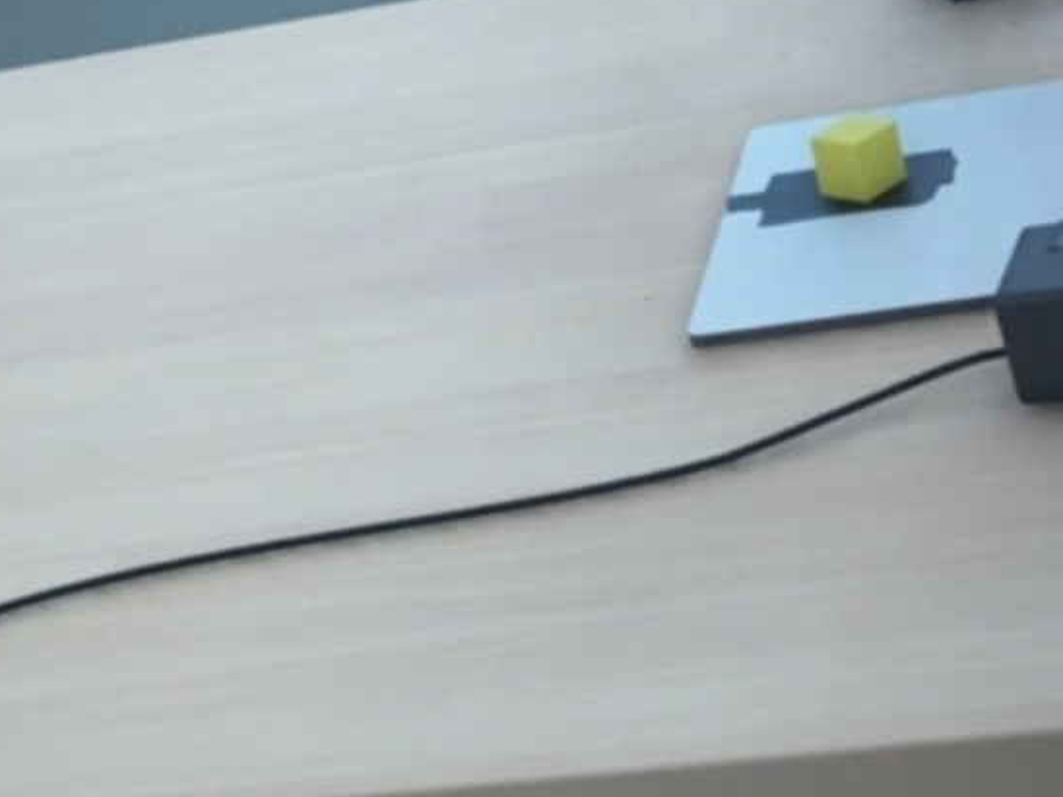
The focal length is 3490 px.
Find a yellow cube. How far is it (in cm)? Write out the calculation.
Pixel: (838, 150)
Endpoints: (814, 167), (901, 149)
Span in pixels = sqrt((901 - 814)**2 + (167 - 149)**2) = 89 px
Actual span ~ 3.5 cm
Depth = focal length * actual span / span in pixels = 3490 * 3.5 / 89 = 137.2 cm
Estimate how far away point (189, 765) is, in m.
1.128
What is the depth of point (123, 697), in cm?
118.1
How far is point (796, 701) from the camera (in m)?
1.065
